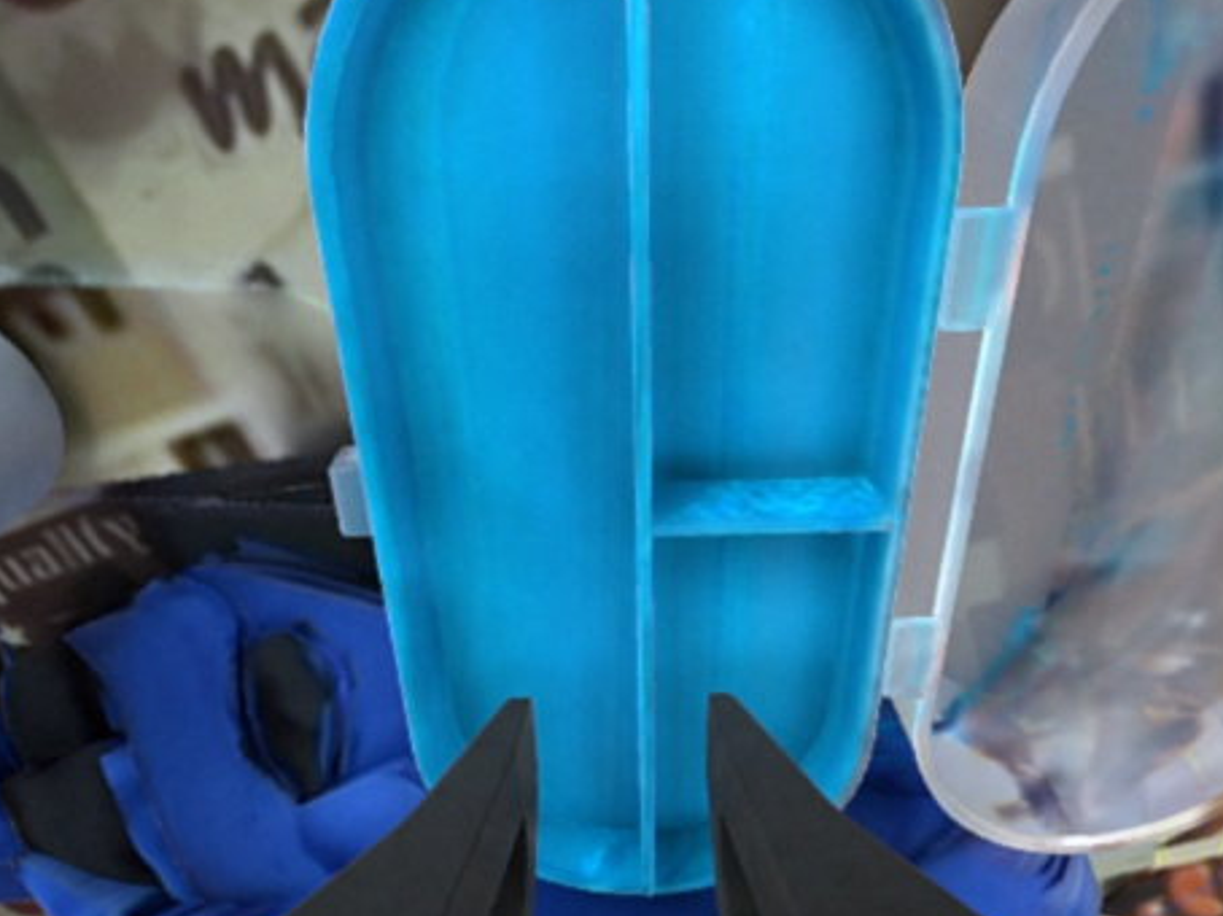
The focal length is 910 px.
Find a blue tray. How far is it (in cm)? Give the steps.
Pixel: (588, 286)
Edge pixels: (326, 292), (928, 386)
Size in pixels = √((928 − 326)² + (386 − 292)²) = 609 px
Real size ≈ 6.9 cm
Distance from the camera = focal length × real size / size in pixels = 910 × 6.9 / 609 = 10.3 cm
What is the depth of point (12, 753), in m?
0.228
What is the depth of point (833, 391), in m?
0.116
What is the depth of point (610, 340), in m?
0.113
